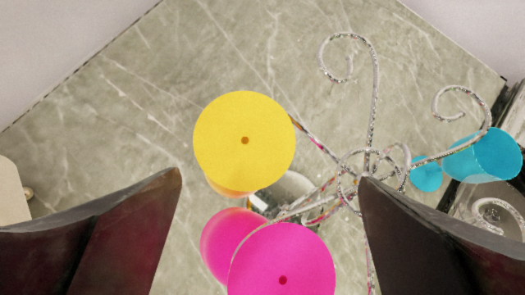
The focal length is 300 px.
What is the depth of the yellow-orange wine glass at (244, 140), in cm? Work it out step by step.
True size: about 7.5 cm
Endpoints: (198, 164), (289, 118)
Apparent size = sqrt((289 - 198)^2 + (164 - 118)^2) = 102 px
Depth = focal length * true size / apparent size = 300 * 7.5 / 102 = 22.1 cm
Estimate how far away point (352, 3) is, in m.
0.706
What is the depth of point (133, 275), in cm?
10.9
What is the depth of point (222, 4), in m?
0.652
